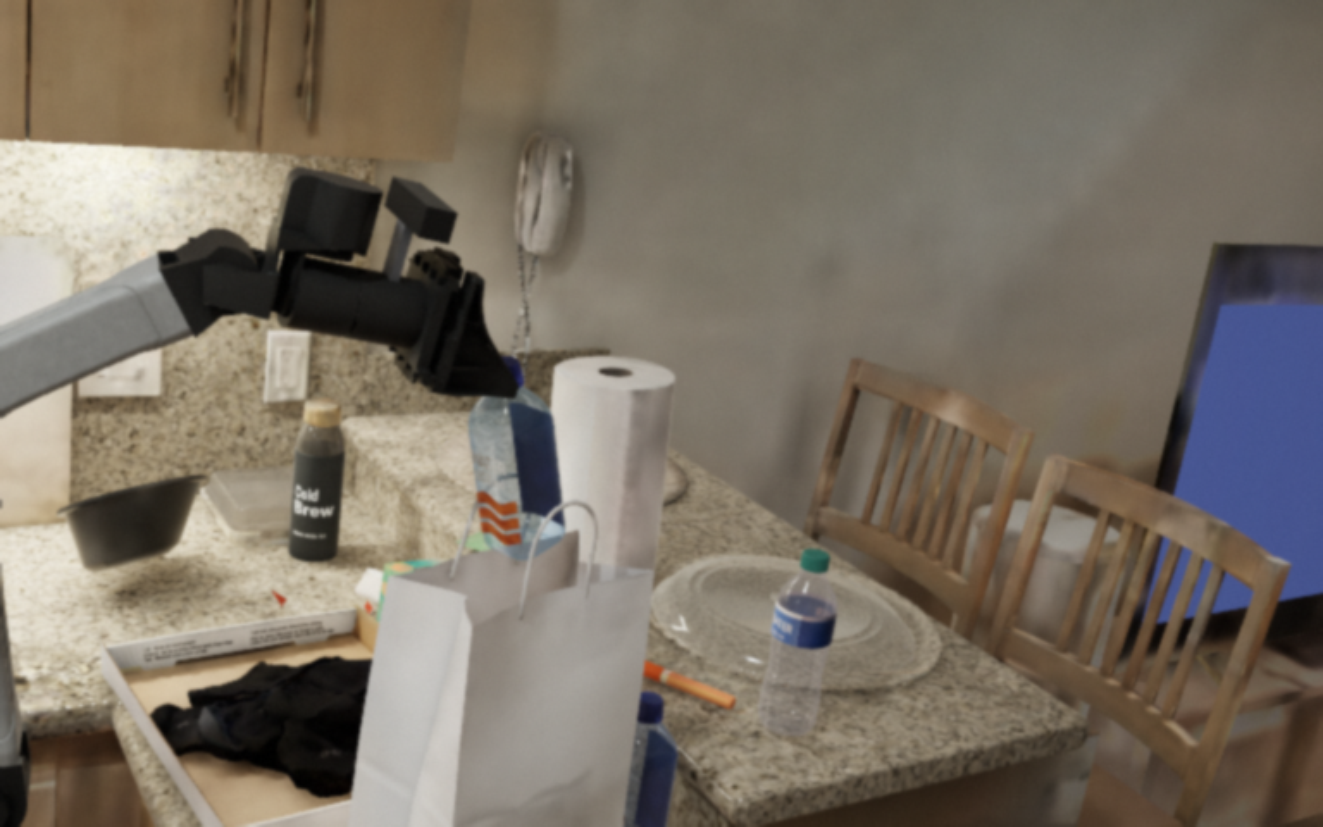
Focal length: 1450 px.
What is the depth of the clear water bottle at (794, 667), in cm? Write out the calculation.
Real span ≈ 18.0 cm
Edge pixels: (781, 735), (813, 573)
Span in pixels = √((813 - 781)² + (735 - 573)²) = 165 px
Distance = focal length · real span / span in pixels = 1450 · 18.0 / 165 = 158.2 cm
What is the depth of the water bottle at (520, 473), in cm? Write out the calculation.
Real span ≈ 7.3 cm
Edge pixels: (475, 479), (559, 468)
Span in pixels = √((559 - 475)² + (479 - 468)²) = 85 px
Distance = focal length · real span / span in pixels = 1450 · 7.3 / 85 = 124.5 cm
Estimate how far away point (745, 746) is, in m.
1.515
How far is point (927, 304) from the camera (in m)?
2.970
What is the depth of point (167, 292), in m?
1.060
